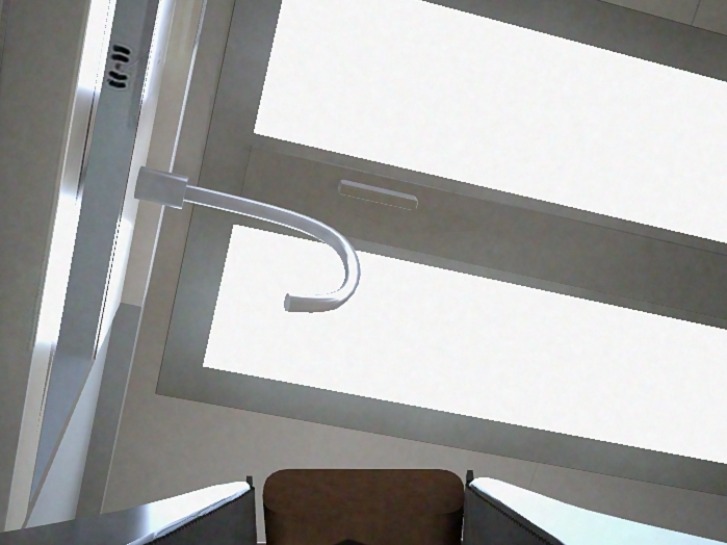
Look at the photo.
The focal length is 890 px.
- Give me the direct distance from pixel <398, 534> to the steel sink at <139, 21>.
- 103.7 centimeters
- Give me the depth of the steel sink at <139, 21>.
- 106.4 centimeters
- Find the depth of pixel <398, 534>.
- 12.2 centimeters
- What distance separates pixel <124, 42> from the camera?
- 107.1 centimeters
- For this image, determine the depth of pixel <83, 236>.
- 114.7 centimeters
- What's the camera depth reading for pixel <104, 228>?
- 114.4 centimeters
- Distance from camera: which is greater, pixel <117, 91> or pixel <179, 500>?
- pixel <117, 91>
